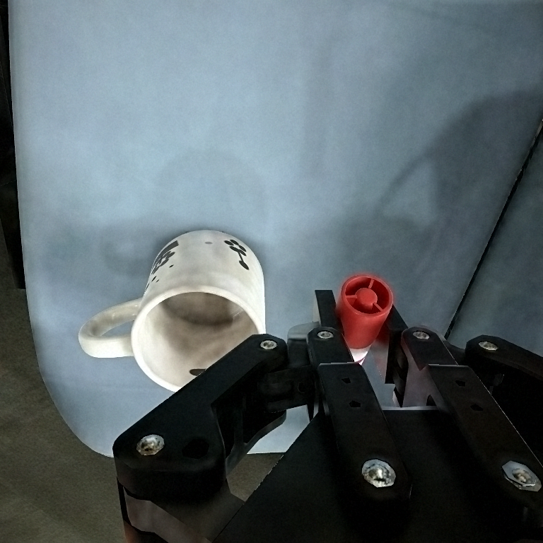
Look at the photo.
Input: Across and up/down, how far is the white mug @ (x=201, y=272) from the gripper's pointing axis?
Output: 8.0cm left; 1.5cm down
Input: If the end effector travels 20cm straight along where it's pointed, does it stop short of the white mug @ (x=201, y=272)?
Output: nope
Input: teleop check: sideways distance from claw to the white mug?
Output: 8.0cm left
